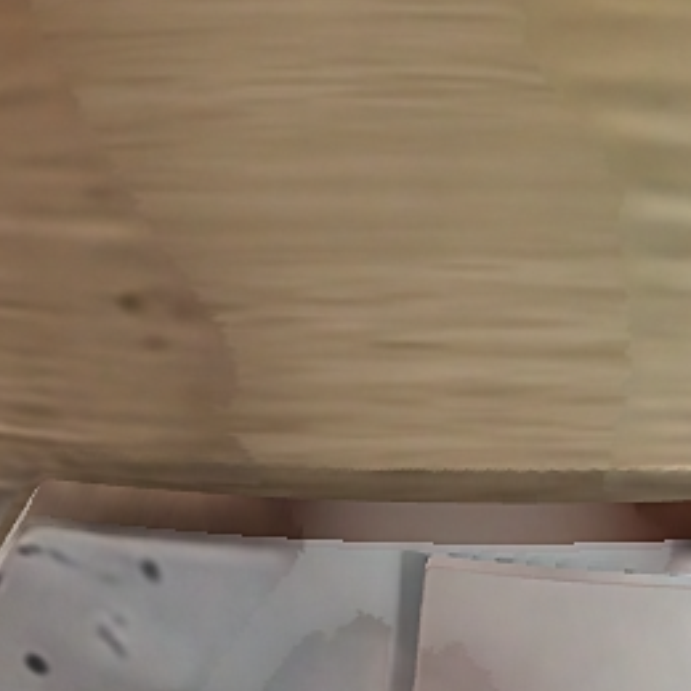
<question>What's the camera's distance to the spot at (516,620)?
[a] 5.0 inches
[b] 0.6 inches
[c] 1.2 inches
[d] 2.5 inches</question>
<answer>a</answer>
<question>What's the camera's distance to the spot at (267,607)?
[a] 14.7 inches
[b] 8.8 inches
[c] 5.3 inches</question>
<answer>c</answer>
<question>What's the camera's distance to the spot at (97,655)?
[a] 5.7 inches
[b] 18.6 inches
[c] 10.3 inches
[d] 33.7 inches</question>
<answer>a</answer>
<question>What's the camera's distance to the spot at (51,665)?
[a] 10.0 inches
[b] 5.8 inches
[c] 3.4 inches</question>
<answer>b</answer>
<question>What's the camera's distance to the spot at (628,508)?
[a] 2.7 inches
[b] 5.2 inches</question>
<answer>b</answer>
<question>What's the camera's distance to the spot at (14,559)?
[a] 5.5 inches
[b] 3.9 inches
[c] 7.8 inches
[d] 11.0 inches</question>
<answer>a</answer>
